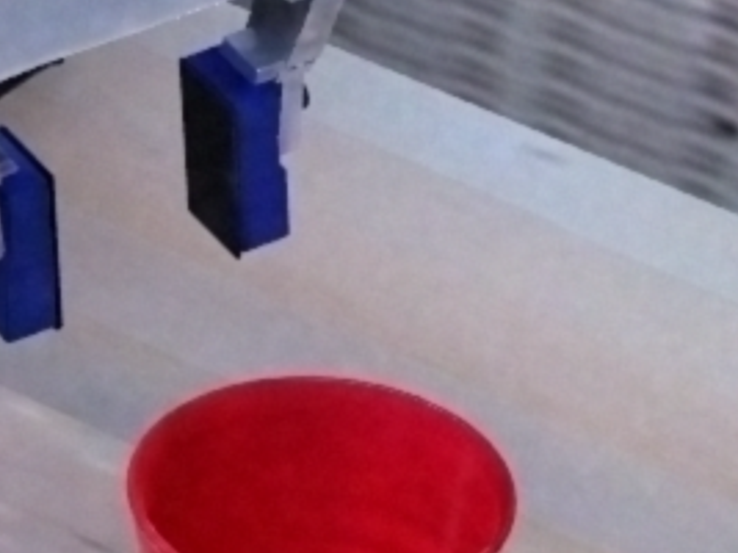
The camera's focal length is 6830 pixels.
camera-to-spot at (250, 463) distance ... 1.37 meters.
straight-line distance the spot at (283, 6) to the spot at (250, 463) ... 0.14 meters.
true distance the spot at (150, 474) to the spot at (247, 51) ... 0.12 meters.
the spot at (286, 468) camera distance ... 1.37 meters.
